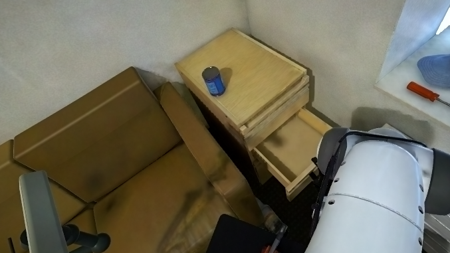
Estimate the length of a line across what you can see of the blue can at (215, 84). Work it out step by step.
Actual size: about 13.2 cm
Edges: (207, 67), (220, 95)
Size in the image = sqrt((220 - 207)^2 + (95 - 67)^2) = 31 px
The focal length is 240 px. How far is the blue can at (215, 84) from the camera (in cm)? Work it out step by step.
Depth = focal length * actual size / size in the image = 240 * 13.2 / 31 = 102.2 cm
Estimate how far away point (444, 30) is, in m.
0.939
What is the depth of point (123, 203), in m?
1.141
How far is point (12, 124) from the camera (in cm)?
98.1
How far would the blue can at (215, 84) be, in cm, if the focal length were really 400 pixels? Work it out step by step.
Depth = focal length * actual size / size in the image = 400 * 13.2 / 31 = 170.3 cm
